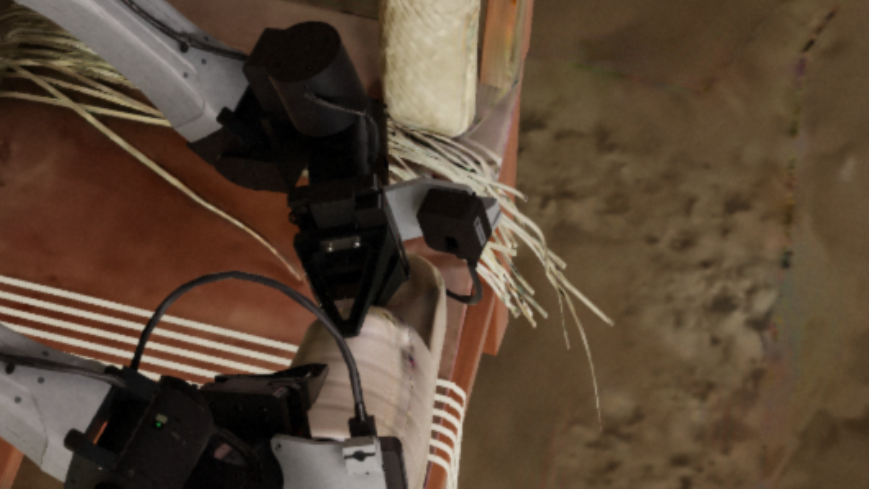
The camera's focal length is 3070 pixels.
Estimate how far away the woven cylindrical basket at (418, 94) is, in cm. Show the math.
Real size ~ 7.6 cm
Opposite edges: (379, 31), (476, 37)
Size in the image = sqrt((476 - 379)**2 + (37 - 31)**2) = 97 px
Depth = focal length * real size / size in the image = 3070 * 7.6 / 97 = 240.5 cm
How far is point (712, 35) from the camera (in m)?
3.022
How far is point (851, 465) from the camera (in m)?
2.767
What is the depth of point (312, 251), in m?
2.100
